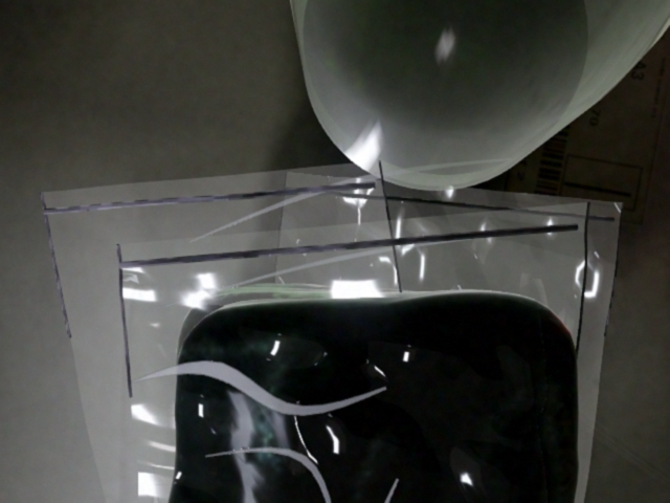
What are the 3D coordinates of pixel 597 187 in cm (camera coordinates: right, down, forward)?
(7.3, -1.8, 22.2)

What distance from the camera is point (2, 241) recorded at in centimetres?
22.4

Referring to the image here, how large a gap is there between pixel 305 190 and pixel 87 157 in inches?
3.61

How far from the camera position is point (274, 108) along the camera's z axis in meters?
0.225

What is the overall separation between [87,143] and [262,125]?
49mm

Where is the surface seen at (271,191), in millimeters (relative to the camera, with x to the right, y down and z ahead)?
(-13, -12, 163)

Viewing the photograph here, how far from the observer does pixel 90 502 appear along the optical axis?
219 millimetres

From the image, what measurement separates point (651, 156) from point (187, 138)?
0.129 metres

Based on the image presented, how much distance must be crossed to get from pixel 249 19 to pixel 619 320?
0.132 meters

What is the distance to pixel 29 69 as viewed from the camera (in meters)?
0.226

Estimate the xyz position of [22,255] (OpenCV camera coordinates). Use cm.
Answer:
(-8.7, 0.1, 22.3)

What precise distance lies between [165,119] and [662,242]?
0.142 m

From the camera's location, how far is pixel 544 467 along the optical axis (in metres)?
0.139

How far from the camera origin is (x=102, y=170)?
22.4cm

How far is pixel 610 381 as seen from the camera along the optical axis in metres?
0.219

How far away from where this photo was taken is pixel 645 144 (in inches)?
8.76

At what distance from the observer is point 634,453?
21.8 centimetres
